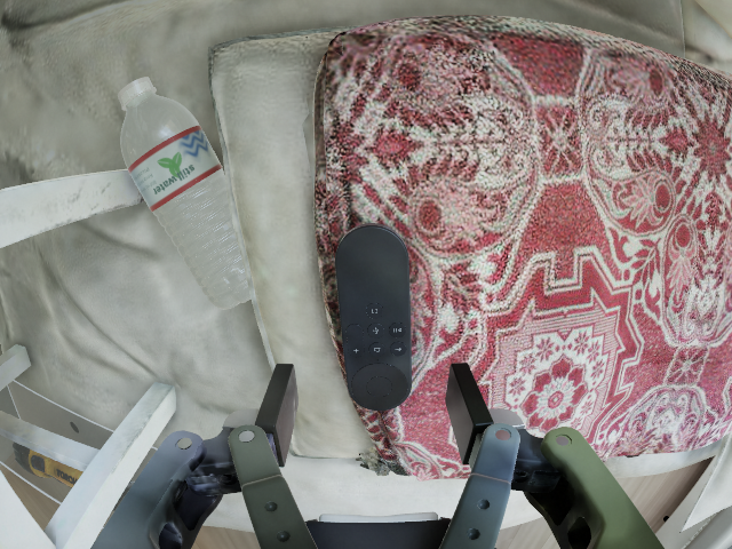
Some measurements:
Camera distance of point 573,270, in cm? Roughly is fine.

20 centimeters, roughly.

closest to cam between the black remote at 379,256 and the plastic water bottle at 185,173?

Going with the black remote.

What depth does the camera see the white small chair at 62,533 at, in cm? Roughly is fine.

16 centimeters, roughly.

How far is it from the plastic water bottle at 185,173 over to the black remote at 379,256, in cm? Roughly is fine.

They're about 15 centimeters apart.

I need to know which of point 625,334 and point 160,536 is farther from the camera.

Farther: point 625,334

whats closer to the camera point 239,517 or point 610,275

Point 610,275 is nearer.

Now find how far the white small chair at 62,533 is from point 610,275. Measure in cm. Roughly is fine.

That's roughly 42 centimeters.

